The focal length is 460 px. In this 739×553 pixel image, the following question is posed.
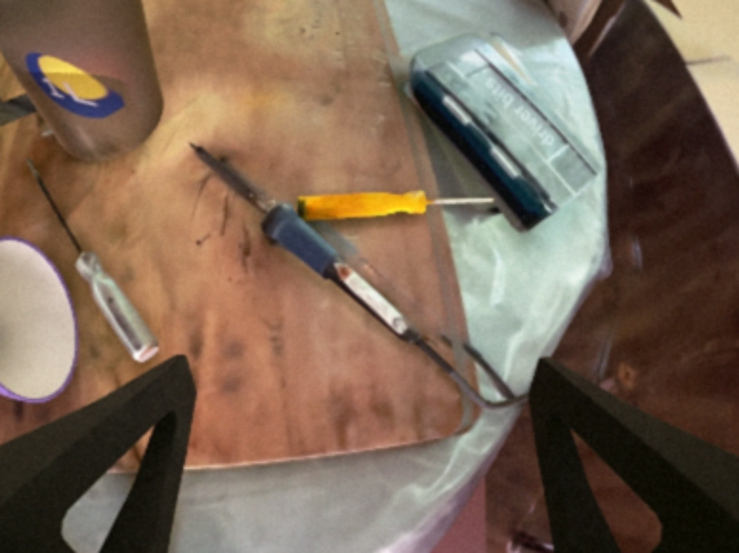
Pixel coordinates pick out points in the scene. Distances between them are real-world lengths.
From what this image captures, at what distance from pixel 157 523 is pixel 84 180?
32.5cm

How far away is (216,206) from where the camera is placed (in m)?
0.336

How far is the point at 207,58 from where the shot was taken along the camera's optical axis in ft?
1.248

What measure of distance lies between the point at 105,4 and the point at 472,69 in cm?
32.5

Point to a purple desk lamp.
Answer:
[27,317]

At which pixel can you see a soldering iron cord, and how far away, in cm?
(443, 363), 32.6 cm

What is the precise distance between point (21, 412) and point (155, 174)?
210mm

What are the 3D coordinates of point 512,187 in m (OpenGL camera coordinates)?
(0.125, 0.078, -0.387)

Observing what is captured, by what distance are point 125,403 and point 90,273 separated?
25.4 centimetres

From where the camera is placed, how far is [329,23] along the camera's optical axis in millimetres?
424

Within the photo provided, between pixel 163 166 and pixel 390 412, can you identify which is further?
pixel 163 166

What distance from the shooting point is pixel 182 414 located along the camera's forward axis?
4.09 inches

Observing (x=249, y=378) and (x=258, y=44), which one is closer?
(x=249, y=378)

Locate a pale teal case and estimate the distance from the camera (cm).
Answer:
[455,69], 40.6 cm

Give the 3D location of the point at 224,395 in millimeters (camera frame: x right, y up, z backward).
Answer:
(-98, -80, -295)

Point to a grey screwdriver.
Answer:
(126, 313)

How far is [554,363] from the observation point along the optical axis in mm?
104

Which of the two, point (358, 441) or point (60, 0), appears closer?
point (60, 0)

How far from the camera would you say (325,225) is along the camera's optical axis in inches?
13.79

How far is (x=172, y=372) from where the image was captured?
0.327 ft

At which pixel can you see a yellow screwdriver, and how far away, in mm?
(375, 206), 346 mm

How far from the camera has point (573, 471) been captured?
0.309 ft

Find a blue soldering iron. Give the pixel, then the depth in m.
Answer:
(300, 245), 0.317 m
